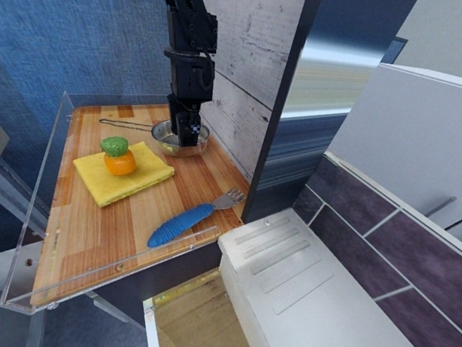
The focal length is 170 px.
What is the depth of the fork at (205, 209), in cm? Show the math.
Actual span ~ 13.6 cm
Edge pixels: (147, 242), (239, 191)
Apparent span = sqrt((239 - 147)**2 + (242 - 191)**2) = 105 px
Depth = focal length * actual span / apparent span = 170 * 13.6 / 105 = 22.0 cm
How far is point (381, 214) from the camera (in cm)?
15.8
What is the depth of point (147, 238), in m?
0.19
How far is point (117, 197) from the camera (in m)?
0.22
